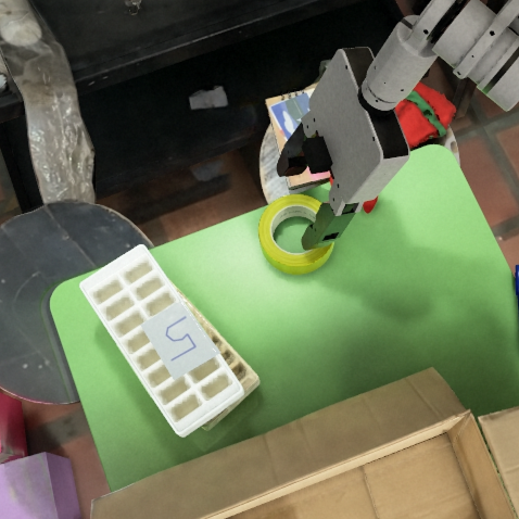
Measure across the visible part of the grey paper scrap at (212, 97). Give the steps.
True size ~ 8.0 cm
Edges: (190, 103), (225, 95)
Apparent size = sqrt((225 - 190)**2 + (103 - 95)**2) = 36 px
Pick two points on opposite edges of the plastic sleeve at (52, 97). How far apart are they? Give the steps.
True size ~ 8.4 cm
Edges: (25, 105), (77, 90)
Apparent size = sqrt((77 - 25)**2 + (105 - 90)**2) = 54 px
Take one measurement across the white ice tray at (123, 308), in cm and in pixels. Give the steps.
True size ~ 10.1 cm
Edges: (96, 313), (162, 270)
Apparent size = sqrt((162 - 96)**2 + (313 - 270)**2) = 79 px
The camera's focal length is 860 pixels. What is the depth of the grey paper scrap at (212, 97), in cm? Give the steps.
Distance = focal length * true size / apparent size = 860 * 8.0 / 36 = 191.1 cm
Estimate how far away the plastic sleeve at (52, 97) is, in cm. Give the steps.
Distance = focal length * true size / apparent size = 860 * 8.4 / 54 = 133.8 cm
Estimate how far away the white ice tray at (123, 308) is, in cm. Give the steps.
Distance = focal length * true size / apparent size = 860 * 10.1 / 79 = 109.9 cm
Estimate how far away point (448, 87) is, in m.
2.159
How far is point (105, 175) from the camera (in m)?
1.843
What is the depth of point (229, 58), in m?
1.938
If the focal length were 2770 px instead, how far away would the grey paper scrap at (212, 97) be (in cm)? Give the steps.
Distance = focal length * true size / apparent size = 2770 * 8.0 / 36 = 615.6 cm
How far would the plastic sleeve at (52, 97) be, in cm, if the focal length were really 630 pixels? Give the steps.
Distance = focal length * true size / apparent size = 630 * 8.4 / 54 = 98.0 cm
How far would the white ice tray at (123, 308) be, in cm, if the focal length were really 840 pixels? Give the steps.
Distance = focal length * true size / apparent size = 840 * 10.1 / 79 = 107.4 cm
